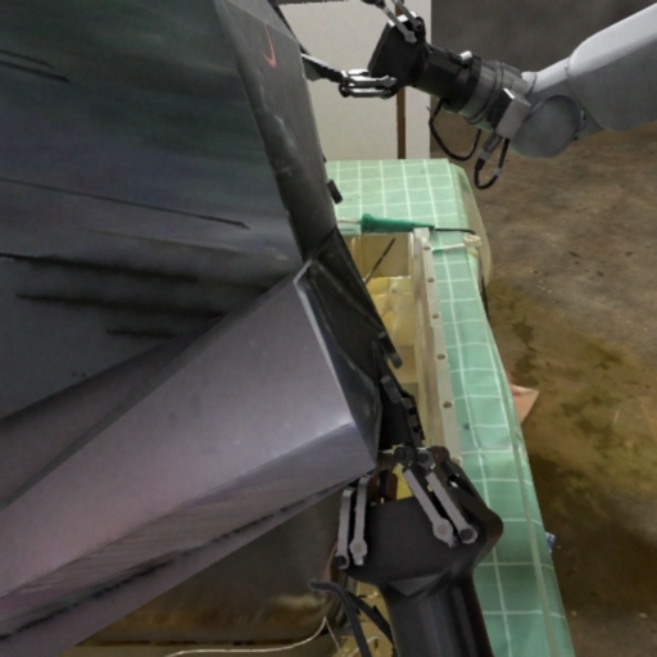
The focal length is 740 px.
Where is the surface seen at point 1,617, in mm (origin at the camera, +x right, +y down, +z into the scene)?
(-192, 170, 437)

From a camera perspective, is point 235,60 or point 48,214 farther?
point 48,214

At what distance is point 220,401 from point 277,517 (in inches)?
2.78

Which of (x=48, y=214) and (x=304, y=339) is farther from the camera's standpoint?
(x=48, y=214)

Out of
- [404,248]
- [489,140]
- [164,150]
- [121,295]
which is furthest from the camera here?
[404,248]

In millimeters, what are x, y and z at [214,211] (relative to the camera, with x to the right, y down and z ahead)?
(-64, -66, 418)

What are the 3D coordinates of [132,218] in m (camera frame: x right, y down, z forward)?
(-0.112, -0.063, 0.425)

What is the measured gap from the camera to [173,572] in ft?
1.397

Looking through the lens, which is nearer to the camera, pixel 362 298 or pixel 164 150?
pixel 164 150

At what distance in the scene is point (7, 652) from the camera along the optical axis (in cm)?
46.5

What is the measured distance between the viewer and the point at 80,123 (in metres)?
0.411

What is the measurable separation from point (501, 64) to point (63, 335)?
0.606 metres

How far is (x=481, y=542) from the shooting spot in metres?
0.375

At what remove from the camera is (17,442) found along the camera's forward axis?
1.561ft

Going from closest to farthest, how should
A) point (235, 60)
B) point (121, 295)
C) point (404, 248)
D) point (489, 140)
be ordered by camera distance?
point (235, 60)
point (121, 295)
point (489, 140)
point (404, 248)

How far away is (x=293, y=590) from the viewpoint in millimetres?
601

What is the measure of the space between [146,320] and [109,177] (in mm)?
85

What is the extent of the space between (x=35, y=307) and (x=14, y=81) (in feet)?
0.424

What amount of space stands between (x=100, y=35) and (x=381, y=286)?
666 millimetres

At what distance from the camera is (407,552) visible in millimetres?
395

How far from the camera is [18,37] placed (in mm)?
401

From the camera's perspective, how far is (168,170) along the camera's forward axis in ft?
1.357

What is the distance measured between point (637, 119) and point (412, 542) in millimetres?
603
